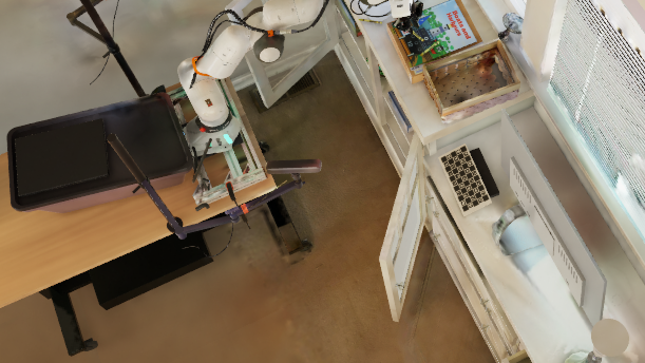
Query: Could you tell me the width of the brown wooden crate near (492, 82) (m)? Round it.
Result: 0.3 m.
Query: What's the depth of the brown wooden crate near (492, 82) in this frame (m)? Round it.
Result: 3.3 m.
